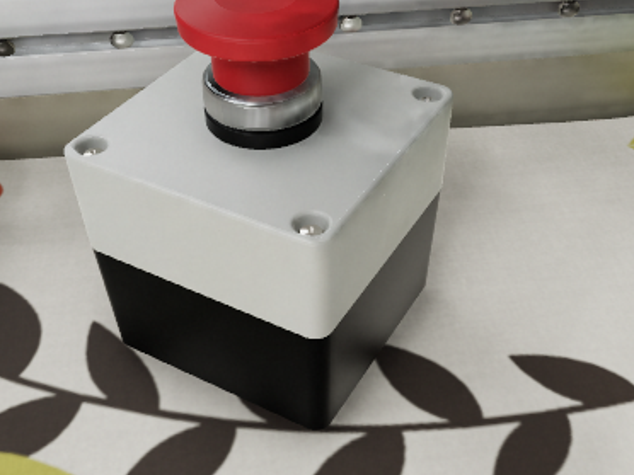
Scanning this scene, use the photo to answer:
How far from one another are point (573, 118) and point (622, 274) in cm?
9.5

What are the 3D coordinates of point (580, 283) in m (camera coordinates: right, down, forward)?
(0.084, 0.015, 0.248)

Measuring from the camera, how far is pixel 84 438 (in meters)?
0.204

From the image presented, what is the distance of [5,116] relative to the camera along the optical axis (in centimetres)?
29.1

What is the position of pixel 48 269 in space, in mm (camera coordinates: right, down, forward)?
(-88, 11, 256)

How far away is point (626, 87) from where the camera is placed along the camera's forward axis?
12.54 inches

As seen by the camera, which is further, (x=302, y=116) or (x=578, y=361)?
(x=578, y=361)

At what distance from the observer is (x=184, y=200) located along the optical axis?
0.566ft

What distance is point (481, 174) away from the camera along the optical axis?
0.962ft

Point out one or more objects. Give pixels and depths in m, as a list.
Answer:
- red button box [302,269]: 0.166 m

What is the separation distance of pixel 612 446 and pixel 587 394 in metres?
0.018

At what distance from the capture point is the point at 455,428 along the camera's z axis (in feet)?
0.673

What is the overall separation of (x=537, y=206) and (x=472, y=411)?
97 millimetres

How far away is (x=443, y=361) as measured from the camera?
0.733 feet

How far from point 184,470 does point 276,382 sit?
0.033m

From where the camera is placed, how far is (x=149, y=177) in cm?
17.8

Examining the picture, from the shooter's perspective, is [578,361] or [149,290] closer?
[149,290]
